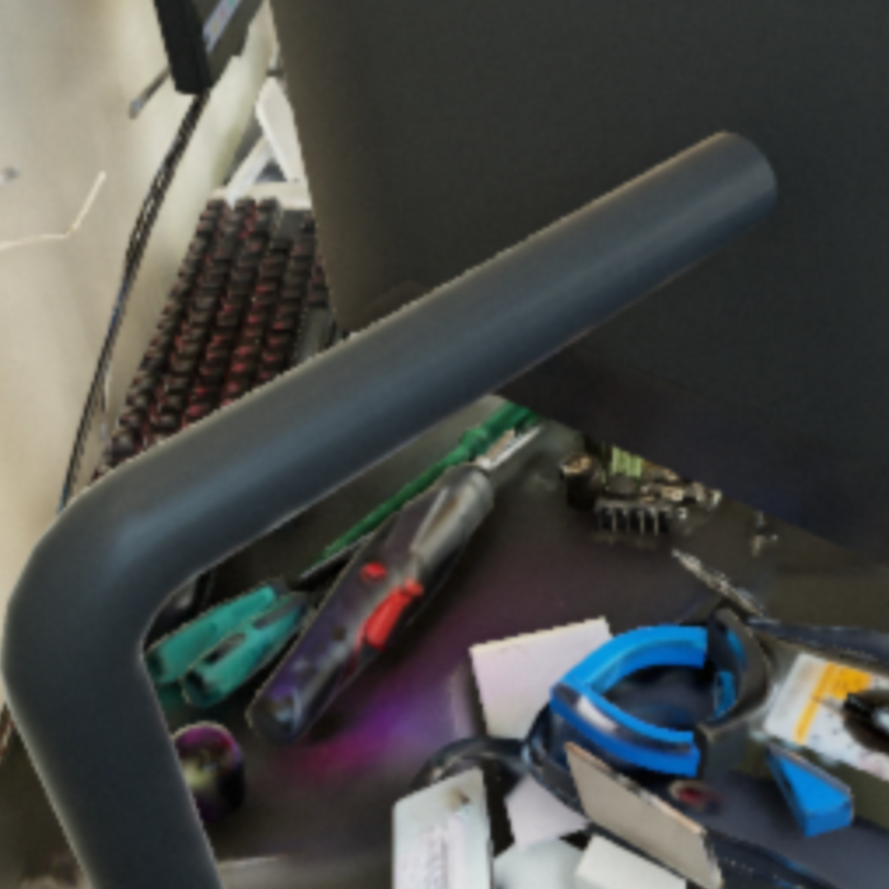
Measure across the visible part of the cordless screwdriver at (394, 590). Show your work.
True size ≈ 4.5 cm
Edge pixels: (353, 559), (421, 611)
Apparent size = sqrt((421 - 353)^2 + (611 - 559)^2) = 86 px
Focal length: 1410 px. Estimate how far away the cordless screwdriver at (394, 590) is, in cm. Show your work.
Depth = focal length * true size / apparent size = 1410 * 4.5 / 86 = 73.8 cm
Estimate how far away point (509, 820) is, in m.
0.661
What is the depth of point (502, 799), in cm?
67.1
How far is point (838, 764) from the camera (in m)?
0.597
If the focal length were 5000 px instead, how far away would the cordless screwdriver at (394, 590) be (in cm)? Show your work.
Depth = focal length * true size / apparent size = 5000 * 4.5 / 86 = 261.6 cm
